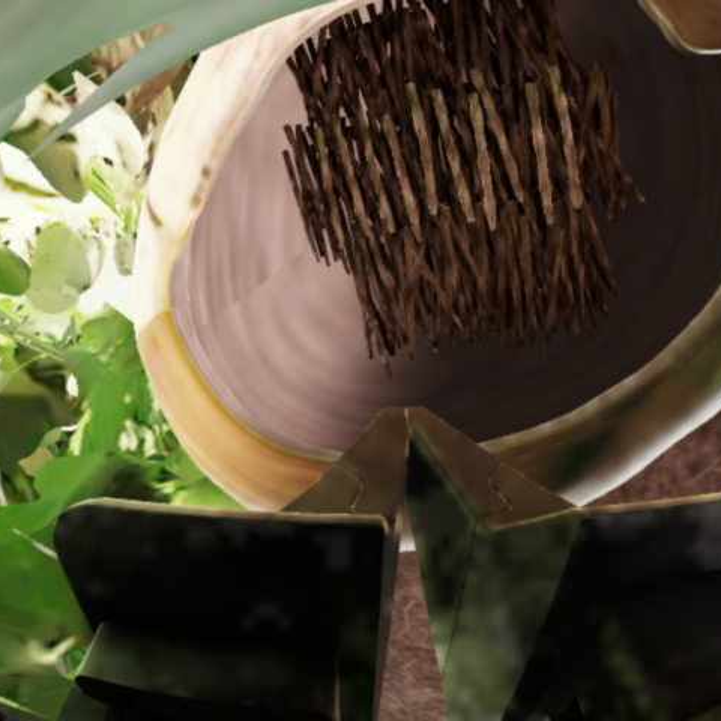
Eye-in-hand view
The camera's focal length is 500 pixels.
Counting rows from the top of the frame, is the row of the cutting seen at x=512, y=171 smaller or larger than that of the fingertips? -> Smaller
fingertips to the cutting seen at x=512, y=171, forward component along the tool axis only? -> 19.4 cm
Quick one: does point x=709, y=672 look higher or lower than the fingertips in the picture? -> Lower
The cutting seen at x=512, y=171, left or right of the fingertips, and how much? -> Right by 7.9 cm
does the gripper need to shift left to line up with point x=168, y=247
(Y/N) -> Y
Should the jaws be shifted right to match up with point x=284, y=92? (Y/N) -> N
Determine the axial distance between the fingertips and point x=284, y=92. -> 29.4 cm
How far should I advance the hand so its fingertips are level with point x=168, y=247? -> 15.4 cm
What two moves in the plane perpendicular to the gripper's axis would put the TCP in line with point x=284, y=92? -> Left by 7.0 cm, up by 12.2 cm
